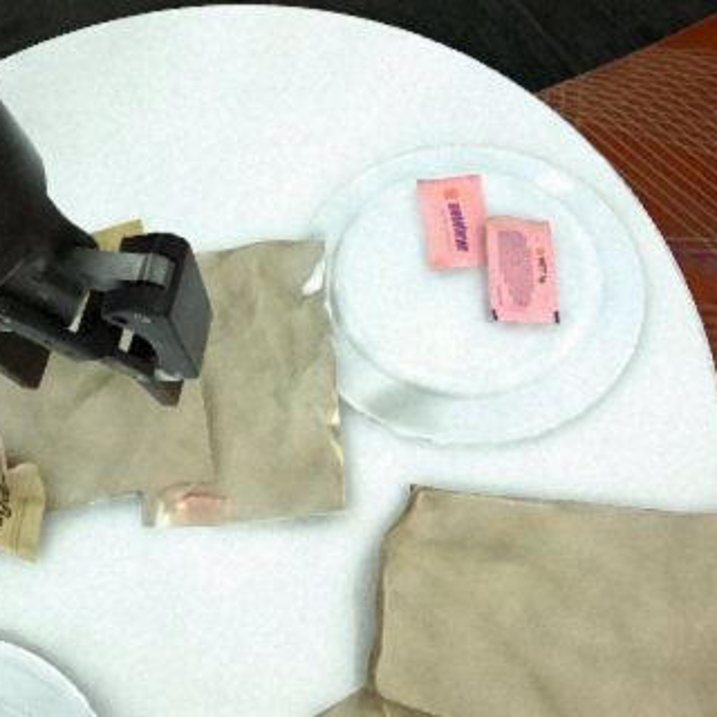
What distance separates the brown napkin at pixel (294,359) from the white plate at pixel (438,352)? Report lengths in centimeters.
7.6 centimetres
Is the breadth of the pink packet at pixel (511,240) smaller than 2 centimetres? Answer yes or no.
No
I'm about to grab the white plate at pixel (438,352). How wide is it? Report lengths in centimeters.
16.5 centimetres
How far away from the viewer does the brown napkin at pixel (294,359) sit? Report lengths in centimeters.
39.0 centimetres
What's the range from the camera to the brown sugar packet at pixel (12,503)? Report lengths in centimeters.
37.6 centimetres
